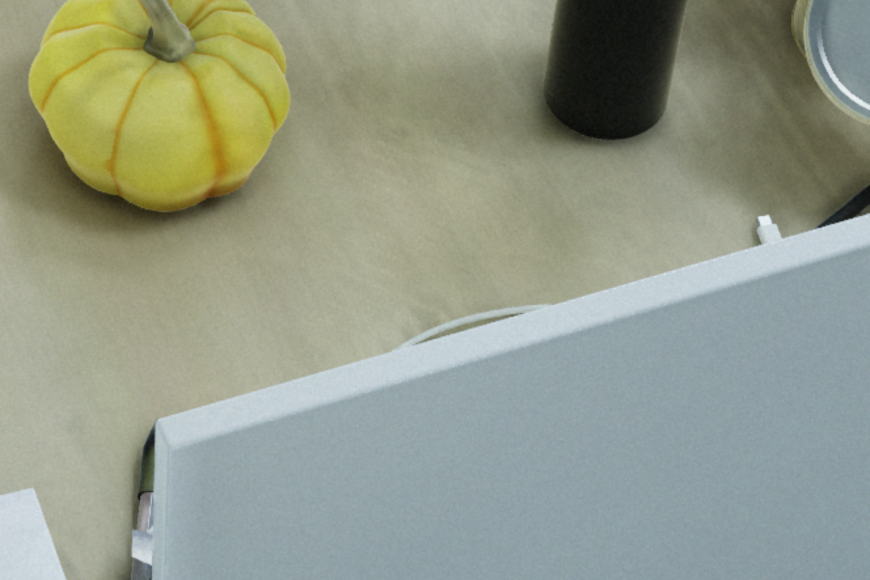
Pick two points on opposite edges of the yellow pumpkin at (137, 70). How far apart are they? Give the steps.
True span ≈ 12.6 cm
Opposite edges: (55, 14), (262, 157)
Span in pixels = √((262 - 55)² + (157 - 14)²) = 252 px
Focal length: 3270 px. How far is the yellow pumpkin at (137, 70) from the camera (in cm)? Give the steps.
Depth = focal length · true span / span in pixels = 3270 · 12.6 / 252 = 163.5 cm
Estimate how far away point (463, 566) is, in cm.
106.8
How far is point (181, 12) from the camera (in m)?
1.607
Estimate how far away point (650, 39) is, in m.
1.593
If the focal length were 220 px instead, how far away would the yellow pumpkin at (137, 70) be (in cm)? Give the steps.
Depth = focal length · true span / span in pixels = 220 · 12.6 / 252 = 11.0 cm
